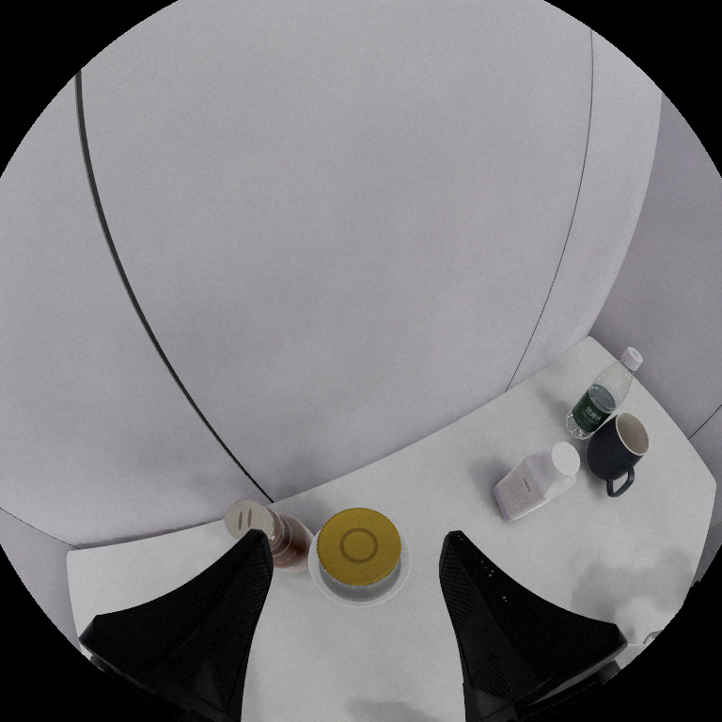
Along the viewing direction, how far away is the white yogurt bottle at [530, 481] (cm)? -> 23.8 cm
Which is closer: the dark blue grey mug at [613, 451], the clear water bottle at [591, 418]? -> The dark blue grey mug
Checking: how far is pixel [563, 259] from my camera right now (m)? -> 0.269 m
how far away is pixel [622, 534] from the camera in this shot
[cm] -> 22.6 cm
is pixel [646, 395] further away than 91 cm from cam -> Nope
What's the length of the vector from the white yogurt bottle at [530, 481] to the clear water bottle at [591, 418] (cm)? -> 19.6 cm
